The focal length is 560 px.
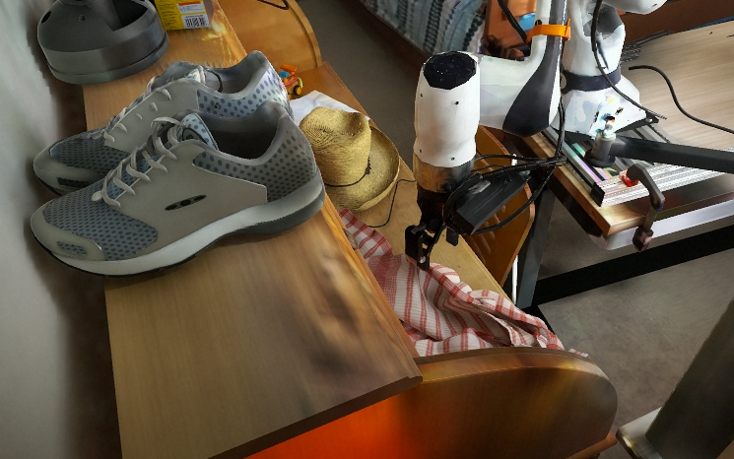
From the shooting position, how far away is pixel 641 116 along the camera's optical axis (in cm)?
127.2

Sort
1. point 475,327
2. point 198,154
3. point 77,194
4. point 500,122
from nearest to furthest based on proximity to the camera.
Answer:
point 198,154, point 77,194, point 500,122, point 475,327

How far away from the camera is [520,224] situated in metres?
1.119

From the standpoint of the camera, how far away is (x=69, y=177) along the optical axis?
21.66 inches

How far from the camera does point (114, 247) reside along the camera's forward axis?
49.0 centimetres

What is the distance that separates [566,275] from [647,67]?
126.4 cm

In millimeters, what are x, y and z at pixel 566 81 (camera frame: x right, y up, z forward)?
(429, 320, 1204)

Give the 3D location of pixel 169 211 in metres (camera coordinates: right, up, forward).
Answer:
(-0.172, 0.016, 0.490)

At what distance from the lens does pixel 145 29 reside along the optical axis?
0.779 m

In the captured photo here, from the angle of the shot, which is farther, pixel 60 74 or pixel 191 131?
pixel 60 74

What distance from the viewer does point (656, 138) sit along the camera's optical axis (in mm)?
1231

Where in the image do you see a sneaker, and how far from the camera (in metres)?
(216, 179), 0.489 metres

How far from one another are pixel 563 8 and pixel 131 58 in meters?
0.589

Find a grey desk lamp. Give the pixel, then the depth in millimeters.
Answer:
(128, 21), 802 millimeters

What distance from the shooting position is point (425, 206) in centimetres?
84.6

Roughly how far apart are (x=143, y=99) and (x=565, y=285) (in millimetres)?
1513

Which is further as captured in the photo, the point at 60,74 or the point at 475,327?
the point at 475,327

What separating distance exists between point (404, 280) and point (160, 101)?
53.2 cm

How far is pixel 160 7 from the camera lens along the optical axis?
85.0 cm
